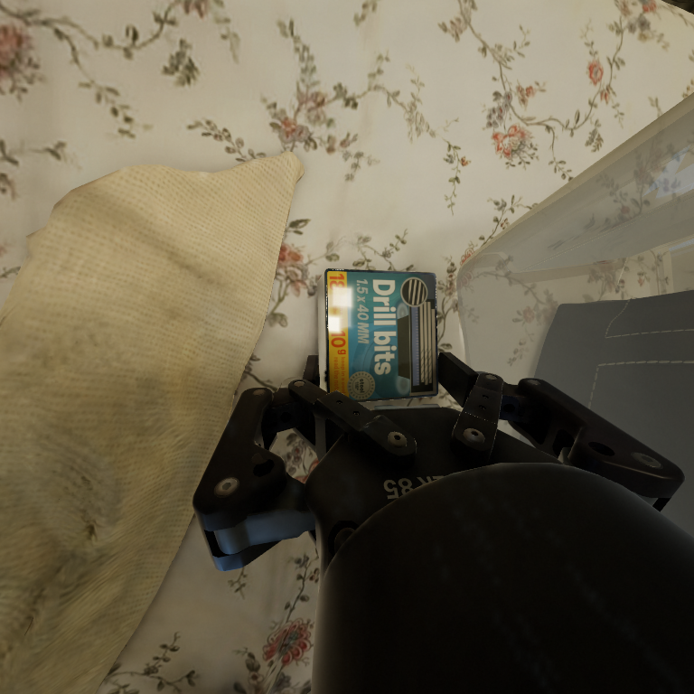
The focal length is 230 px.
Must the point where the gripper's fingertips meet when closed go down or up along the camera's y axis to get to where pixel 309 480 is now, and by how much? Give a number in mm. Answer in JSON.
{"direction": "down", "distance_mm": 30}

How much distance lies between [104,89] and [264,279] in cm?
13.8

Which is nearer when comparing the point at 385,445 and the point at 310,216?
the point at 385,445

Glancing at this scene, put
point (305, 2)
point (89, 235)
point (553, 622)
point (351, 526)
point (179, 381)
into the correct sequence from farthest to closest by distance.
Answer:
point (305, 2) > point (179, 381) > point (89, 235) > point (351, 526) > point (553, 622)

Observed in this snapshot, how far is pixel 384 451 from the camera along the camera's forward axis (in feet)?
0.225

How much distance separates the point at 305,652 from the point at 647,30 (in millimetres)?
646

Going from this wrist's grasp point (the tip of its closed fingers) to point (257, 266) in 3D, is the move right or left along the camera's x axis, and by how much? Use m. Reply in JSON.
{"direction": "left", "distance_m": 0.082}

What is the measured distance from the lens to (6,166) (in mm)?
127

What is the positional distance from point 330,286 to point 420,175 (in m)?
0.129

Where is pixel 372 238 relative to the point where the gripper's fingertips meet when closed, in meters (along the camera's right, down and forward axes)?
(-0.002, -0.096, 0.004)

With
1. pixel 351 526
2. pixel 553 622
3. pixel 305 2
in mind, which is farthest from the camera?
pixel 305 2

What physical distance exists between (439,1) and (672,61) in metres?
0.262

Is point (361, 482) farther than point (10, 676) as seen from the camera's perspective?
No

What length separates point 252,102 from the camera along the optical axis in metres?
0.162

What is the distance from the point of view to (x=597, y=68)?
0.210 m

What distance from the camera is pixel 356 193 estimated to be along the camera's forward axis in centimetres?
17.0

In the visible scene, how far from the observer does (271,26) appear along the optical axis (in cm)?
16.1

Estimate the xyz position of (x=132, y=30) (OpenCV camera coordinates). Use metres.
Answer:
(-0.133, -0.197, 0.140)

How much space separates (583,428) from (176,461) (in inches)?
8.03

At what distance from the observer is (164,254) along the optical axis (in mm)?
113

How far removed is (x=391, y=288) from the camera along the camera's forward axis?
154 millimetres

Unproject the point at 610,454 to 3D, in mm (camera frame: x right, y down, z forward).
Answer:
(85, 35, 73)

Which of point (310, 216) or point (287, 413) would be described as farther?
point (310, 216)

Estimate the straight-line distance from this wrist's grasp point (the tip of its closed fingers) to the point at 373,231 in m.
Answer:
0.101

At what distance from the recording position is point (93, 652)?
0.130 m

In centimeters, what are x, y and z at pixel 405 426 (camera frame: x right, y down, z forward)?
(2.3, 3.1, 8.7)

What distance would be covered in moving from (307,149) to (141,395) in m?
0.197
